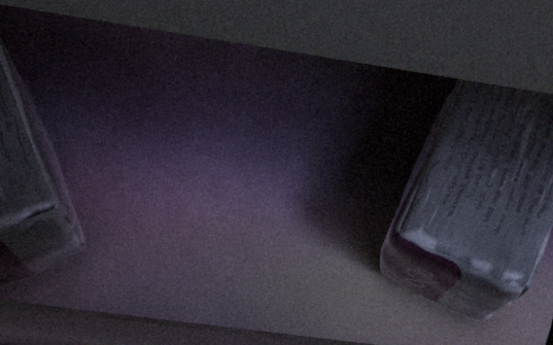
Would you say the spot at pixel (x=459, y=221) is behind the spot at pixel (x=31, y=273), depth-wise, from the camera's view? True or false?
Answer: false
From this vantage point, how far off is the pack @ (x=502, y=225)?
Answer: 355 mm
Camera distance of the spot at pixel (x=549, y=98)?
Answer: 376 mm
Assess if the spot at pixel (x=6, y=216) is at a larger distance from the camera than the spot at pixel (x=442, y=303). True or false?
Answer: false
What's the depth to the spot at pixel (x=460, y=247)?
Answer: 352 mm
Could you tell me how far apart the spot at pixel (x=459, y=221) and the pack @ (x=502, y=225) really are?
Answer: 17 mm
I want to know how far the spot at pixel (x=6, y=216) is from the spot at pixel (x=442, y=303).
Answer: 200 mm
